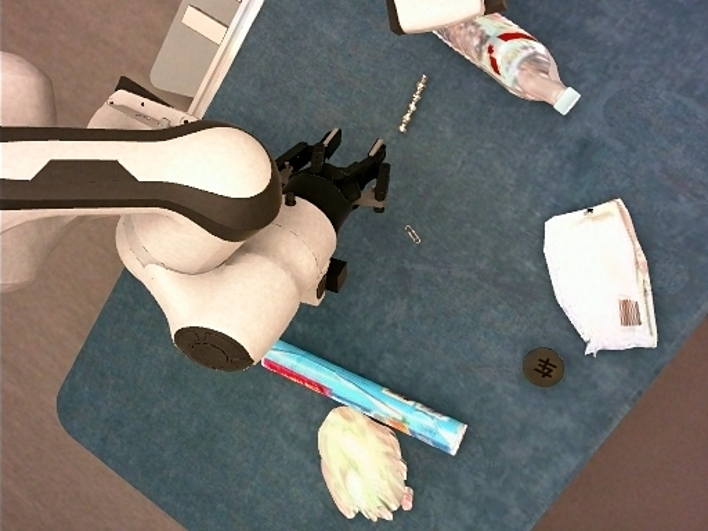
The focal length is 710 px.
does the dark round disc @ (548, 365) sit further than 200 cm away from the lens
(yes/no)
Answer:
No
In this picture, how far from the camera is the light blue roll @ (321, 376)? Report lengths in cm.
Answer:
100.0 cm
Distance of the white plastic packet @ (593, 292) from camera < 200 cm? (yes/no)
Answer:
Yes
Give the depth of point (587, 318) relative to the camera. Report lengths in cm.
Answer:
89.9 cm
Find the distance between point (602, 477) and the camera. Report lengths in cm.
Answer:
167.0 cm
